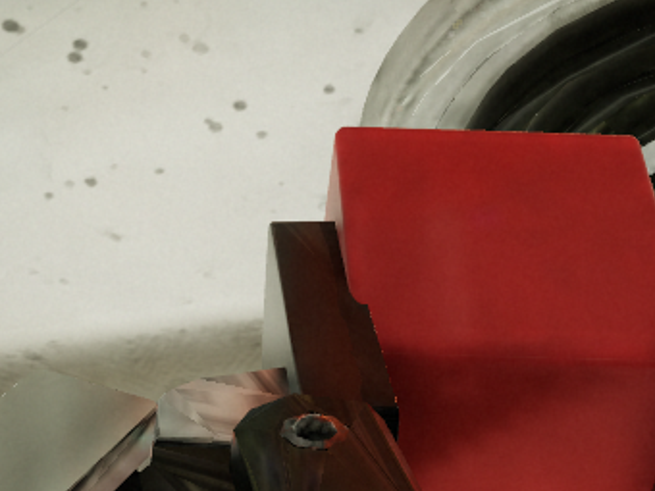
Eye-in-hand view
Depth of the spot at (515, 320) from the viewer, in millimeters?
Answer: Around 153 mm.
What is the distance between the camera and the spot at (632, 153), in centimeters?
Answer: About 17.1 cm.
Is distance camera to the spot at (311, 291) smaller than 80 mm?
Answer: no
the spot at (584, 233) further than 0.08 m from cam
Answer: yes
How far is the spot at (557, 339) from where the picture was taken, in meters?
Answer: The camera is 0.152 m from the spot at (557, 339).
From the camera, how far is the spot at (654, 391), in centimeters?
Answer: 15.4 cm or so.
